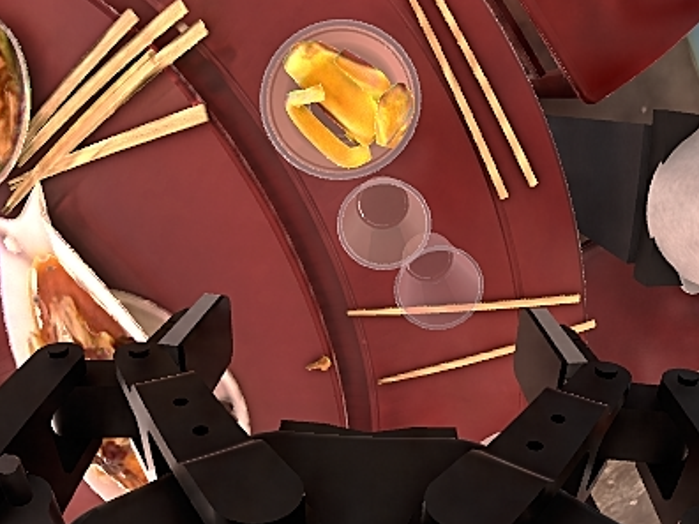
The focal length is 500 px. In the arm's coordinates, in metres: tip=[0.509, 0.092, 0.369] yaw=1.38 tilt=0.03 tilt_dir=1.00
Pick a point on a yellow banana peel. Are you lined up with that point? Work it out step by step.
Yellow banana peel: pixel (387, 115)
Where the gripper would land: (372, 180)
Gap right in the image ≈ 0.008 m
Gap up in the image ≈ 0.058 m
Image right, in the arm's axes = (cos(yaw), sin(yaw)) = (cos(1.38), sin(1.38)) = (0.190, 0.982)
Image up, in the arm's axes = (-sin(yaw), cos(yaw)) = (-0.982, 0.190)
Move = gap right * image right + gap up * image up = 0.008 * (0.190, 0.982) + 0.058 * (-0.982, 0.190) = (-0.055, 0.019) m
Goal = tip + move = (0.509, 0.092) + (-0.055, 0.019) = (0.454, 0.111) m
Length of the move = sqrt((-0.055)^2 + 0.019^2) = 0.058 m
Lined up (within 0.02 m)? 0.058 >= 0.02, so no
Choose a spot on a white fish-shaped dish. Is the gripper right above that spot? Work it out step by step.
White fish-shaped dish: pixel (34, 223)
Where the gripper would land: (372, 180)
Gap right in the image ≈ -0.304 m
Gap up in the image ≈ -0.040 m
Image right, in the arm's axes = (cos(yaw), sin(yaw)) = (cos(1.38), sin(1.38)) = (0.190, 0.982)
Image up, in the arm's axes = (-sin(yaw), cos(yaw)) = (-0.982, 0.190)
Move = gap right * image right + gap up * image up = -0.304 * (0.190, 0.982) + (-0.040) * (-0.982, 0.190) = (-0.018, -0.306) m
Goal = tip + move = (0.509, 0.092) + (-0.018, -0.306) = (0.491, -0.214) m
Length of the move = sqrt((-0.018)^2 + (-0.306)^2) = 0.307 m
Lined up (within 0.02 m)? 0.307 >= 0.02, so no
